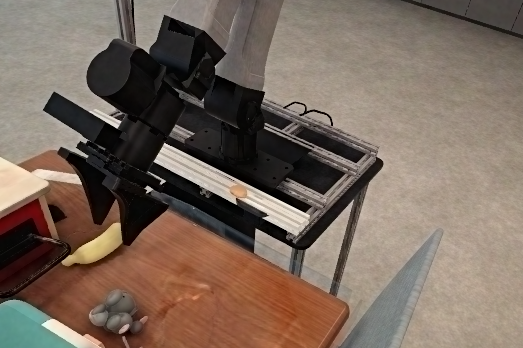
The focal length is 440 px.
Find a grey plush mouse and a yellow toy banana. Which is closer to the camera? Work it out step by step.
Grey plush mouse: at (109, 311), depth ≈ 52.1 cm
Yellow toy banana: at (99, 252), depth ≈ 59.1 cm
Comparison: 52.1 < 59.1
Closer: grey plush mouse
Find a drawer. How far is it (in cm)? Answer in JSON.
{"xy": [28, 240], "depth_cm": 55.4}
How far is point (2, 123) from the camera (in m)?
1.912
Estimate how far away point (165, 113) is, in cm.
55.3
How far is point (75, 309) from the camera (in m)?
0.545
